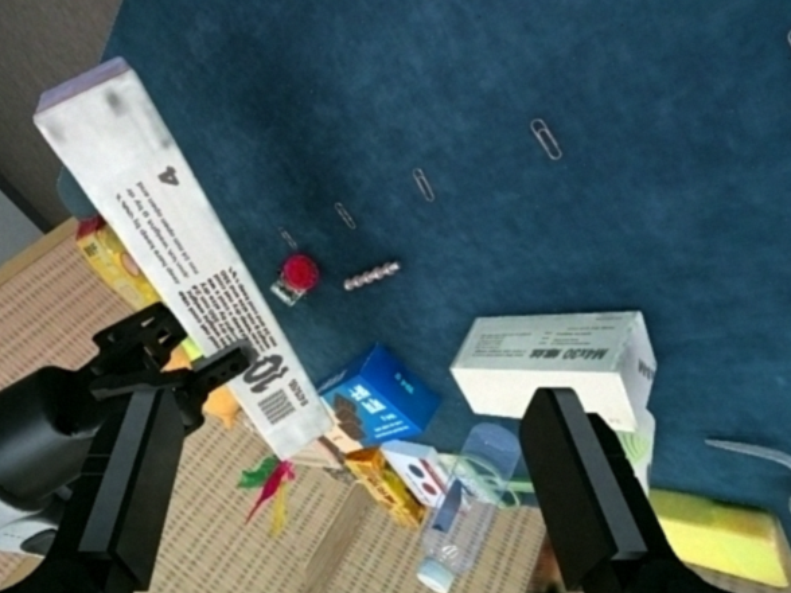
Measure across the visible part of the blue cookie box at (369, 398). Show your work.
Real span ≈ 10.9 cm
Endpoints: (347, 363), (396, 439)
Span in the image = √((396 − 347)² + (439 − 363)²) = 90 px
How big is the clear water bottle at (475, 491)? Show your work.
Real span ≈ 15.3 cm
Endpoints: (441, 563), (505, 429)
Span in the image = √((505 − 441)² + (563 − 429)²) = 148 px
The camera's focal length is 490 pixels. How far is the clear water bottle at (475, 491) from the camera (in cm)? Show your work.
Distance from the camera = focal length × real span / span in the image = 490 × 15.3 / 148 = 50.7 cm
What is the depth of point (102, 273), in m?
0.782
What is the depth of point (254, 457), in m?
1.131
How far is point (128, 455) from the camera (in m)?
0.097
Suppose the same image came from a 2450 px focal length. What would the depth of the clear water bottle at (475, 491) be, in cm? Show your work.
Distance from the camera = focal length × real span / span in the image = 2450 × 15.3 / 148 = 253.3 cm
